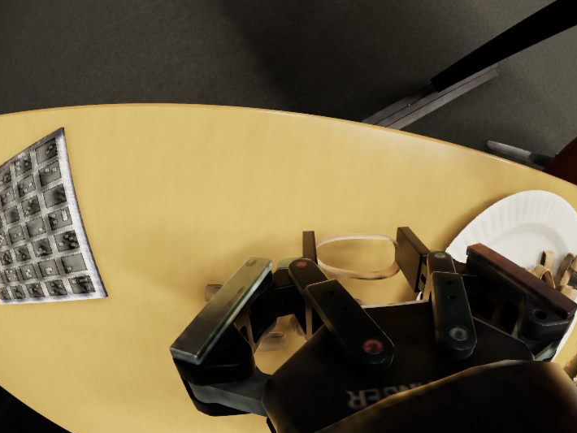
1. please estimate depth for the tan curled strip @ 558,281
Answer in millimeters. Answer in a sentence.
The distance between the camera and the tan curled strip @ 558,281 comes out to 191 millimeters.
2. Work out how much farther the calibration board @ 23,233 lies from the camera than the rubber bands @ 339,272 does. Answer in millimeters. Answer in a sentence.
In this image, the calibration board @ 23,233 is behind the rubber bands @ 339,272 by roughly 42 millimeters.
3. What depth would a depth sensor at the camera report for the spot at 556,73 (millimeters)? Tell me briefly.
The depth of the spot at 556,73 is 784 millimeters.
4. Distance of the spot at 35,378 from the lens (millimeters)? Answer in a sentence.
From the viewpoint of this photo, the spot at 35,378 is 253 millimeters away.
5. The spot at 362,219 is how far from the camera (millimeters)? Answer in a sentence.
The picture puts the spot at 362,219 at a depth of 194 millimeters.
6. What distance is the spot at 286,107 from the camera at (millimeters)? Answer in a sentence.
From the viewpoint of this photo, the spot at 286,107 is 891 millimeters away.
